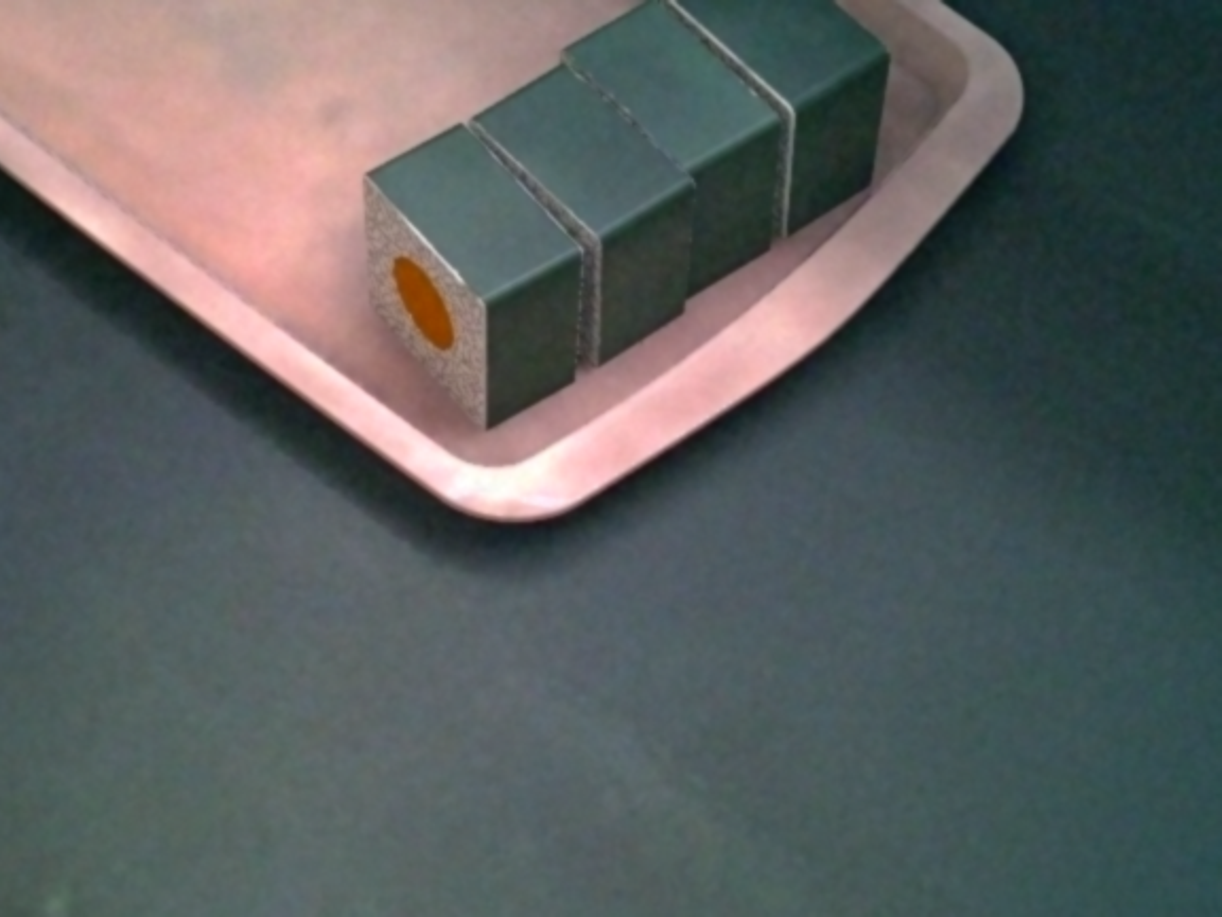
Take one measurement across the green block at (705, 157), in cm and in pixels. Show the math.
Actual size ~ 5.1 cm
Opposite edges: (628, 11), (758, 256)
Size in the image = sqrt((758 - 628)**2 + (256 - 11)**2) = 277 px
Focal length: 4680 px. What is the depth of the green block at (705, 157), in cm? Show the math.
Depth = focal length * actual size / size in the image = 4680 * 5.1 / 277 = 86.2 cm
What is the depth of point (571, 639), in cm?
81.3
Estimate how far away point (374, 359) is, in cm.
84.8
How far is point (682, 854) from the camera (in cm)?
78.6
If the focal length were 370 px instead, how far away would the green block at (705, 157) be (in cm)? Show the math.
Depth = focal length * actual size / size in the image = 370 * 5.1 / 277 = 6.8 cm
